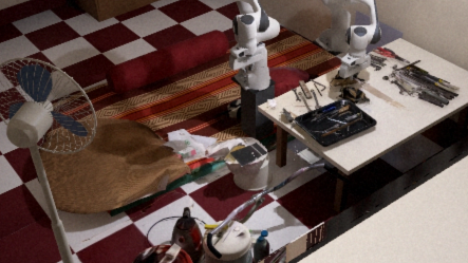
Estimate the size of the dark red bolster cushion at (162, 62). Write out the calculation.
Actual size ≈ 91.2 cm
Edge pixels: (107, 83), (228, 39)
Size in the image = √((228 - 107)² + (83 - 39)²) = 129 px
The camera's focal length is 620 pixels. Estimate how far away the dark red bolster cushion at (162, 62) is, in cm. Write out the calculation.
Distance from the camera = focal length · actual size / size in the image = 620 · 91.2 / 129 = 438.3 cm
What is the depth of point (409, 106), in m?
3.36
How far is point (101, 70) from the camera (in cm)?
454.9
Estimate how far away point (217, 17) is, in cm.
505.1
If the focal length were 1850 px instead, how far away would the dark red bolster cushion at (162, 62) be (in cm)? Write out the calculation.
Distance from the camera = focal length · actual size / size in the image = 1850 · 91.2 / 129 = 1307.9 cm
